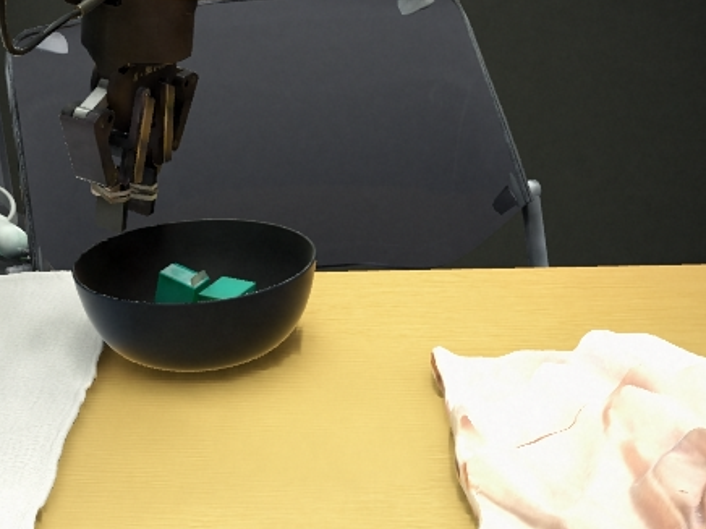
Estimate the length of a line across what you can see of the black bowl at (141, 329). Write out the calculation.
Physical span ~ 15.4 cm
Edges: (82, 305), (312, 285)
Span in pixels = sqrt((312 - 82)**2 + (305 - 285)**2) = 231 px
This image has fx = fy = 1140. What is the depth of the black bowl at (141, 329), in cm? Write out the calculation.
Distance from the camera = focal length * physical span / span in pixels = 1140 * 15.4 / 231 = 76.0 cm
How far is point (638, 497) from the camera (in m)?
0.574
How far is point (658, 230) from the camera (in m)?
2.541
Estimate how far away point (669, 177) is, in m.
2.492
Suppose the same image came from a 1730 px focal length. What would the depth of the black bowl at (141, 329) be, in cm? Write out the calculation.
Distance from the camera = focal length * physical span / span in pixels = 1730 * 15.4 / 231 = 115.3 cm
